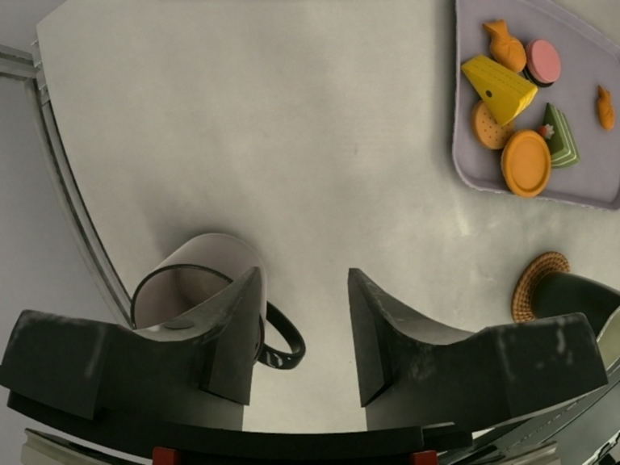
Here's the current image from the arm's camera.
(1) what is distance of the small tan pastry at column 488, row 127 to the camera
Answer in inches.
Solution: 9.3 inches.
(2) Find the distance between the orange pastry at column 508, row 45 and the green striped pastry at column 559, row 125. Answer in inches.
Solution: 3.6 inches.
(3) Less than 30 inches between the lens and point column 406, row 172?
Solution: Yes.
